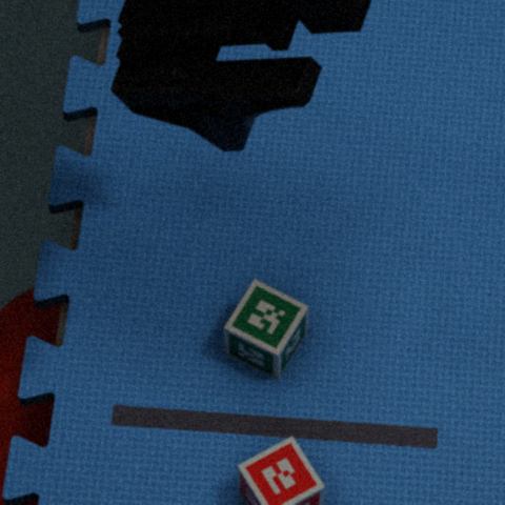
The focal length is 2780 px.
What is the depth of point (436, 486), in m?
1.448
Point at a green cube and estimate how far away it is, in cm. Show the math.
Pixel: (259, 317)
Edges: (247, 364), (284, 294)
Size in the image = √((284 - 247)² + (364 - 294)²) = 79 px
True size ≈ 4.4 cm
Depth = focal length · true size / size in the image = 2780 · 4.4 / 79 = 154.8 cm
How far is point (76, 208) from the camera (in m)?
1.521
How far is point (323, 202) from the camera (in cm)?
151.9
